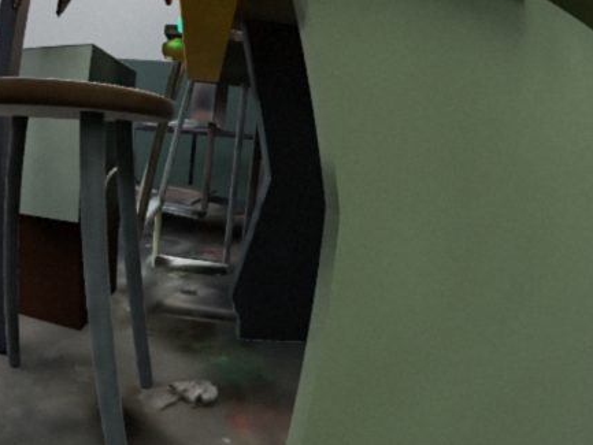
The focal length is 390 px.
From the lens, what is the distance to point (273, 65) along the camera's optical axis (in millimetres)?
662

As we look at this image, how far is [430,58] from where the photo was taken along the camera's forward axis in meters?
0.346

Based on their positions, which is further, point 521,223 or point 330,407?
point 521,223

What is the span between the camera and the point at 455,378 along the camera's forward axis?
373 mm

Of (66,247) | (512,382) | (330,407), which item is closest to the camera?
(330,407)

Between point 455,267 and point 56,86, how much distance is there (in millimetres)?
412

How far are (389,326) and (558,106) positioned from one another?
1.134 ft

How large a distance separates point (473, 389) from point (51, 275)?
0.824 m

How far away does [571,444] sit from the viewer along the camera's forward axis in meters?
0.444

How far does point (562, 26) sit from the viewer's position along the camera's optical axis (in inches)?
15.18

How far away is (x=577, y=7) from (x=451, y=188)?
1.387 ft

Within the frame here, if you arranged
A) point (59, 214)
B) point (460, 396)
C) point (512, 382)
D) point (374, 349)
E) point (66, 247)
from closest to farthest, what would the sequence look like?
point (374, 349), point (460, 396), point (512, 382), point (59, 214), point (66, 247)

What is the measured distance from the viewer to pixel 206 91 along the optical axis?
1680mm

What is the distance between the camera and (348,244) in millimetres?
352

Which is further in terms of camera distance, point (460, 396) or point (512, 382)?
point (512, 382)

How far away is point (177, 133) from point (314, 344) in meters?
1.037

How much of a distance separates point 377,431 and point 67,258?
2.307 feet

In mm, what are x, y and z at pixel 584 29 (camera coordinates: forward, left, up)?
(397, -422, 257)

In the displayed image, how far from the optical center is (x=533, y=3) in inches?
14.49

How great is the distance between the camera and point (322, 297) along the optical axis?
352 millimetres

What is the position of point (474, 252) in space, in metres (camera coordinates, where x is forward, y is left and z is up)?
(0.382, -0.190, -0.031)

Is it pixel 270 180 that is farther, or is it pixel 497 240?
pixel 270 180

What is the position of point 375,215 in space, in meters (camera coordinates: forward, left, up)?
(0.360, -0.075, 0.006)
